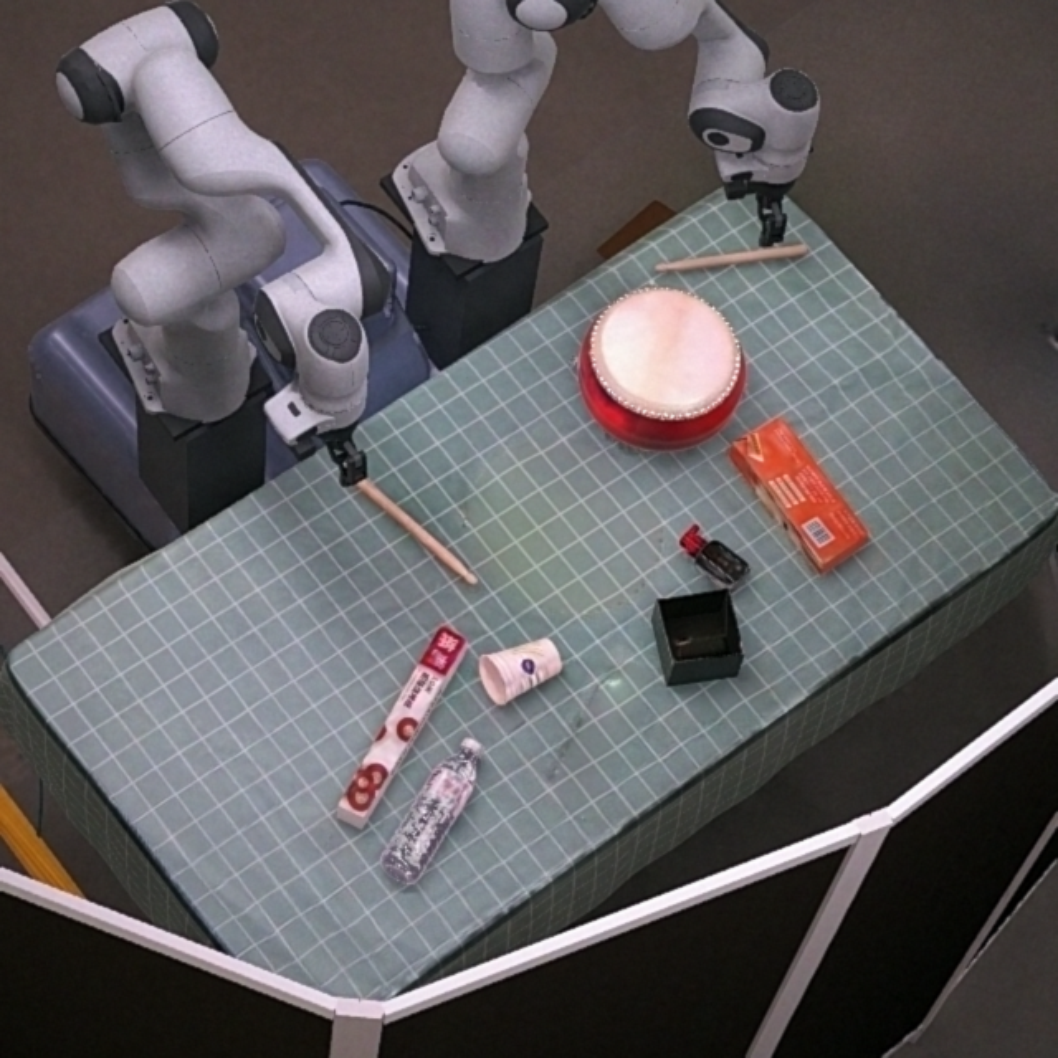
Taking its longest dimension, the orange box at (799, 493) measures about twenty-three centimetres.
The breadth of the black open box at (696, 629) is about twelve centimetres.
The real-world width of the orange box at (799, 493) is close to ten centimetres.
